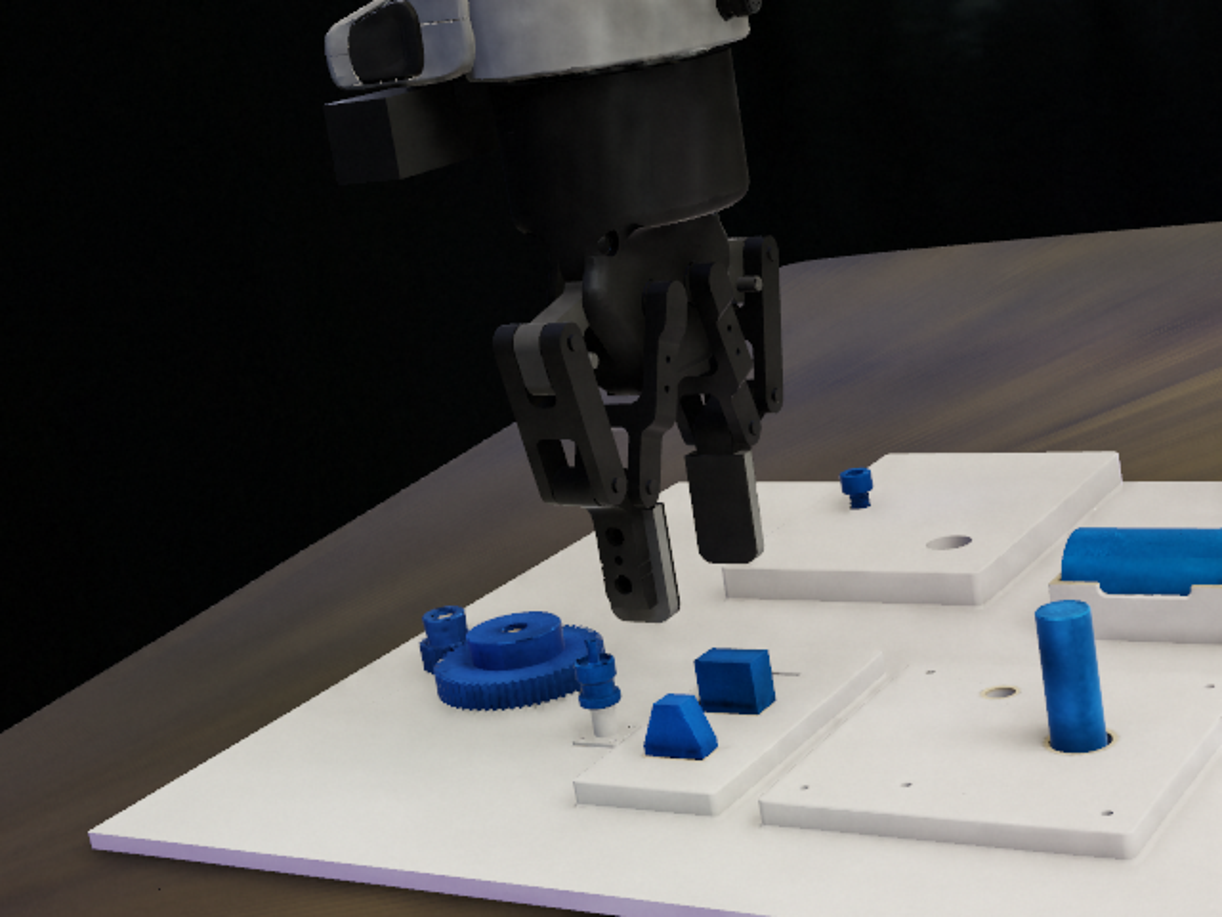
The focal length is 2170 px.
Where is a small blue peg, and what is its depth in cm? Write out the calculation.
Position in the image: (602, 694)
Endpoints: (588, 638), (602, 708)
Apparent size = sqrt((602 - 588)**2 + (708 - 638)**2) = 71 px
Real size ~ 2.3 cm
Depth = focal length * real size / apparent size = 2170 * 2.3 / 71 = 70.3 cm
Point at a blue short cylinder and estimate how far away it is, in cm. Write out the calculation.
Position in the image: (1062, 679)
Endpoints: (1061, 600), (1080, 752)
Apparent size = sqrt((1080 - 1061)**2 + (752 - 600)**2) = 153 px
Real size ~ 4.3 cm
Depth = focal length * real size / apparent size = 2170 * 4.3 / 153 = 61.0 cm
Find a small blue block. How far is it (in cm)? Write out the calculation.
Position in the image: (678, 738)
Endpoints: (647, 726), (712, 726)
Apparent size = 712 - 647 = 65 px
Real size ~ 2.0 cm
Depth = focal length * real size / apparent size = 2170 * 2.0 / 65 = 66.8 cm
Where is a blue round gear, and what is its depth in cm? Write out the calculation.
Position in the image: (539, 650)
Endpoints: (435, 677), (603, 643)
Apparent size = sqrt((603 - 435)**2 + (677 - 643)**2) = 171 px
Real size ~ 6.0 cm
Depth = focal length * real size / apparent size = 2170 * 6.0 / 171 = 76.1 cm
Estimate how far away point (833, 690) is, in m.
0.69
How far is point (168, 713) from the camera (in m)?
0.83
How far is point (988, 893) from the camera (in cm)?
55.8
